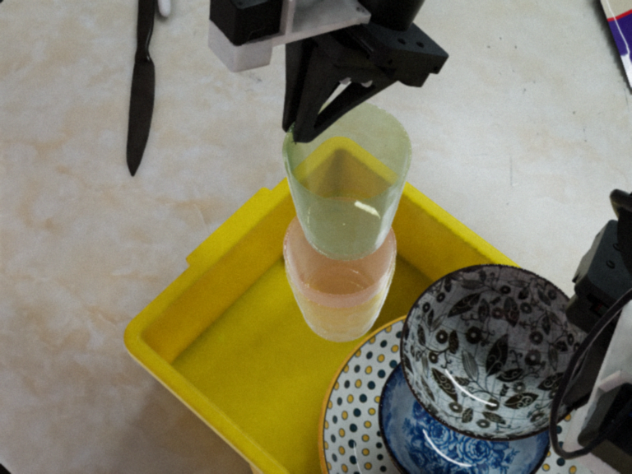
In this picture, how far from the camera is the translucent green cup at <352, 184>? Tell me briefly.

Maybe 74.2 centimetres.

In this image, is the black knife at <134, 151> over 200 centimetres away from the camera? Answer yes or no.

no

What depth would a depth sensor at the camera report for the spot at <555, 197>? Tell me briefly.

Close to 90.1 centimetres.

